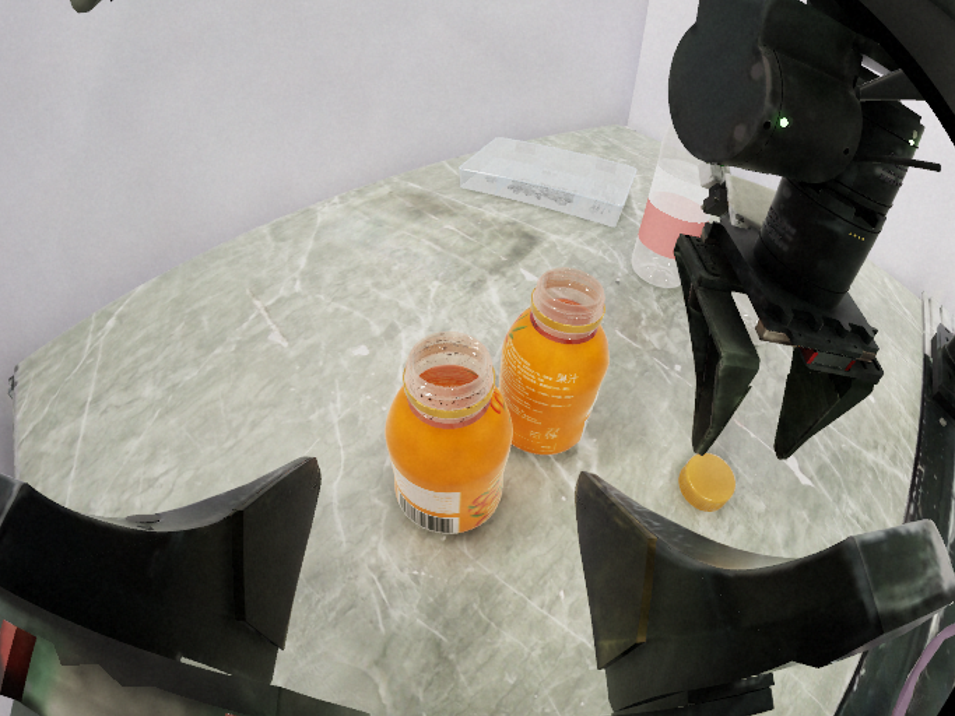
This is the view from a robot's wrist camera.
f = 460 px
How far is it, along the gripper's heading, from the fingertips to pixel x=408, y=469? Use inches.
Roughly 1.4 in.

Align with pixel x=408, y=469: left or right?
Left, no doubt.

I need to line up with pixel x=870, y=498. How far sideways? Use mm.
Around 345 mm right.

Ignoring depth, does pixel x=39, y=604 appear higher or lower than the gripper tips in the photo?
In the photo, pixel x=39, y=604 appears lower than the gripper tips.

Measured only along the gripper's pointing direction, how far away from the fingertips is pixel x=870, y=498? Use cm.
It's 5.0 cm.

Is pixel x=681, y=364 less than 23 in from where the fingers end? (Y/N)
Y

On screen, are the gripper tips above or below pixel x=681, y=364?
In the shot, the gripper tips are below pixel x=681, y=364.

